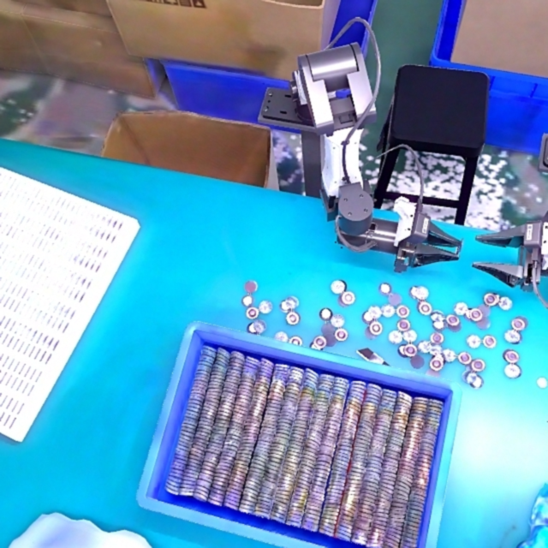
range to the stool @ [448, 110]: 1.84 metres
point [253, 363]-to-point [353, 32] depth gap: 1.23 metres
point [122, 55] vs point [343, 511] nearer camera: Point [343, 511]
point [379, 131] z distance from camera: 2.36 metres
